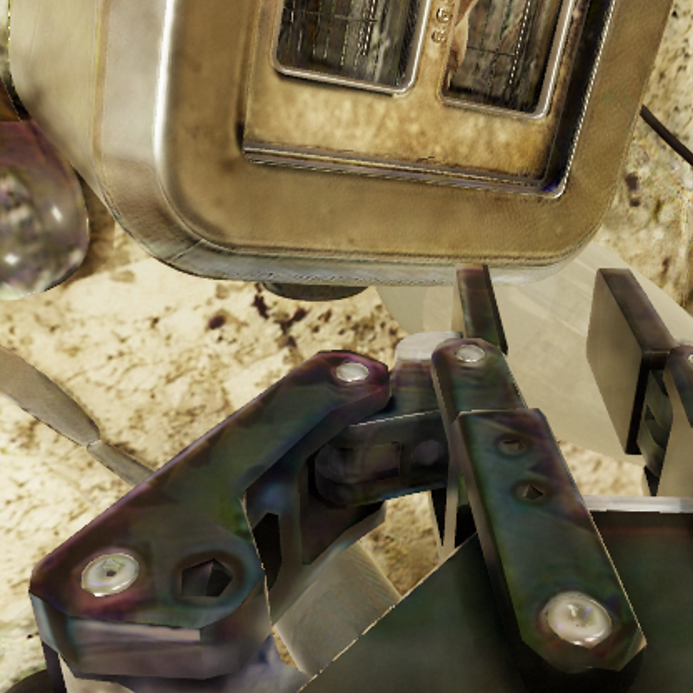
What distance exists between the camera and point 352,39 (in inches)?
10.51

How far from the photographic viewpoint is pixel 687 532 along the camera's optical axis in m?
0.09

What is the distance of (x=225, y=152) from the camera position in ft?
0.68

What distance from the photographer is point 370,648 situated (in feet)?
0.26

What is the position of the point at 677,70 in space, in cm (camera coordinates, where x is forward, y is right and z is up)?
(52.5, 22.8, 19.0)

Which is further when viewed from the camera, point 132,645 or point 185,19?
point 185,19

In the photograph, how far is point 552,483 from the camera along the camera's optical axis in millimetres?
89

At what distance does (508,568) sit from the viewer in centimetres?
7.8

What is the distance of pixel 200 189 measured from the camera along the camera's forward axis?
8.06 inches

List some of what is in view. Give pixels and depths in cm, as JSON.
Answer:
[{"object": "dark spoon", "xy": [10, 207], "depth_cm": 37.1}]

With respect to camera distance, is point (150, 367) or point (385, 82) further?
point (150, 367)

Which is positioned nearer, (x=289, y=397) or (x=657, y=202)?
(x=289, y=397)

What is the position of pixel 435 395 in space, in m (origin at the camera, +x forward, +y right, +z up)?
(0.124, 0.014, -0.008)

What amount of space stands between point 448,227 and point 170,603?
7.19 inches

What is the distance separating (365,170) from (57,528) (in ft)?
1.03

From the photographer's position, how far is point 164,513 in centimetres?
9.3

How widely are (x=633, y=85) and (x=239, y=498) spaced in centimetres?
22.0

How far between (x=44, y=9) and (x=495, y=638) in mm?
257
